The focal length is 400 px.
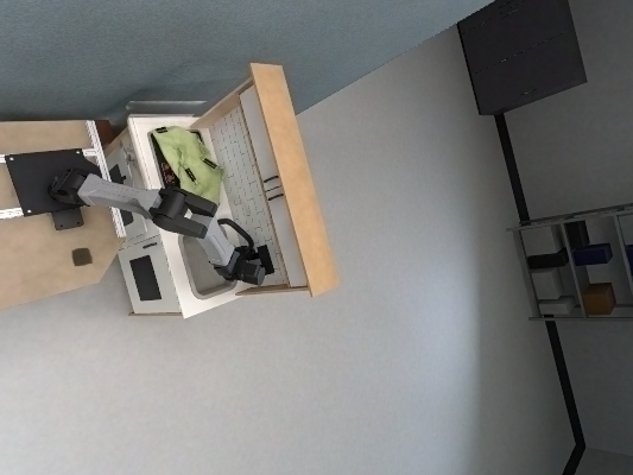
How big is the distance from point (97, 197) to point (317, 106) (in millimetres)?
1956

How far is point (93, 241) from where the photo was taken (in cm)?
109.1

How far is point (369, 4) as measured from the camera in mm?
1144

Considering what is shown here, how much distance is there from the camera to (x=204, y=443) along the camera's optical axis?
1.795m

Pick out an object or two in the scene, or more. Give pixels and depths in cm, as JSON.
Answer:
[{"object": "green cloth", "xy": [179, 149], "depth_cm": 132.3}, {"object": "white door", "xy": [156, 276], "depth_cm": 135.2}]

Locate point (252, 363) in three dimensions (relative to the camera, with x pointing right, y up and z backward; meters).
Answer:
(-0.325, -0.640, -2.026)

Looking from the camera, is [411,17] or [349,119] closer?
[411,17]

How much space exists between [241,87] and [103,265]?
0.637 meters

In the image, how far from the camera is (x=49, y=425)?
1406mm

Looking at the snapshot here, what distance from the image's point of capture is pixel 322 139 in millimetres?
2640

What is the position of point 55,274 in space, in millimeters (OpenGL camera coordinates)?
(-679, -97, -1016)

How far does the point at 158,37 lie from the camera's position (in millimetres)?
998

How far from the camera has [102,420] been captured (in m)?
1.526

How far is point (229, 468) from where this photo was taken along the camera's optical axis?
1860mm

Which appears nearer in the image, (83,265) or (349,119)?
(83,265)

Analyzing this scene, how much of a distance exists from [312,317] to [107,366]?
1130 mm

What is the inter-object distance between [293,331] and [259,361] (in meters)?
0.272

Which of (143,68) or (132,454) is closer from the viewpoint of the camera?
(143,68)
